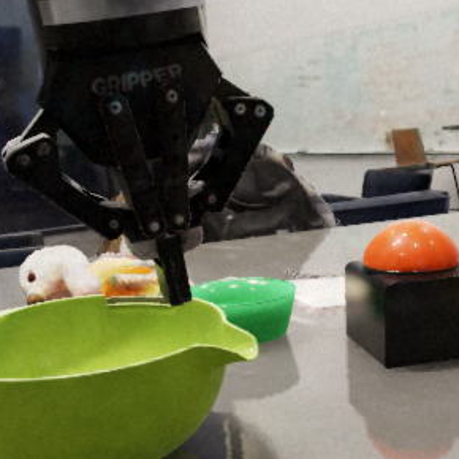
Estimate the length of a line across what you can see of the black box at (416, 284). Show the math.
True span ≈ 12.9 cm
Endpoints: (416, 220), (416, 365)
Span in pixels = 365 - 220 = 145 px
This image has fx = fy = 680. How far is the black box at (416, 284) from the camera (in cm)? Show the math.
Distance = focal length · true span / span in pixels = 680 · 12.9 / 145 = 60.5 cm
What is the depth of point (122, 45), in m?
0.27
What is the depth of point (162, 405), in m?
0.38
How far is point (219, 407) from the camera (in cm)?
52.8
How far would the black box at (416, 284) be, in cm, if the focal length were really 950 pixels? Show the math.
Distance = focal length · true span / span in pixels = 950 · 12.9 / 145 = 84.5 cm
